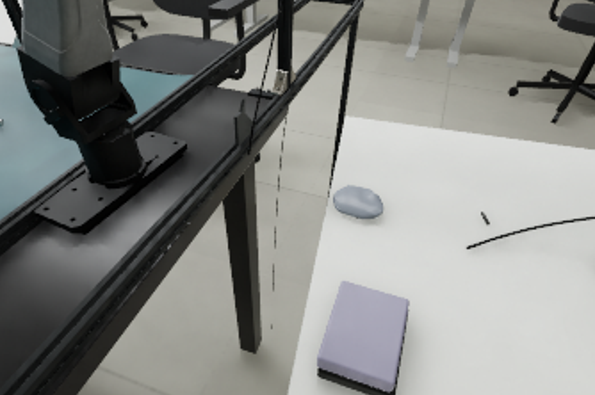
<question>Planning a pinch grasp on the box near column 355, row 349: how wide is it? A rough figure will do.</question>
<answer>About 0.06 m.</answer>
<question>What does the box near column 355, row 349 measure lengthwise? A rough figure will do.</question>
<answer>It's 0.09 m long.</answer>
